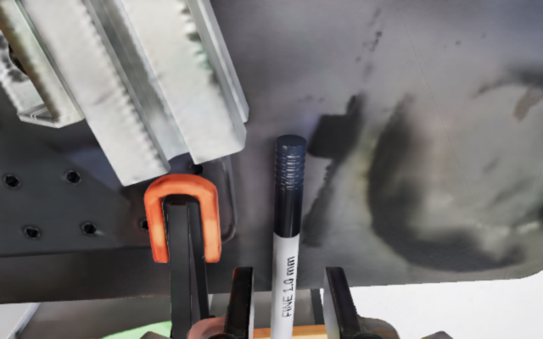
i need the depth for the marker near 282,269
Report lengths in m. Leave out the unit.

0.193

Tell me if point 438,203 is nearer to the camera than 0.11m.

no

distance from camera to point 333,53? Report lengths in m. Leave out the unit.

0.161

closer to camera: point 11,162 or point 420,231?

point 11,162

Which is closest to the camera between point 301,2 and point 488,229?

point 301,2

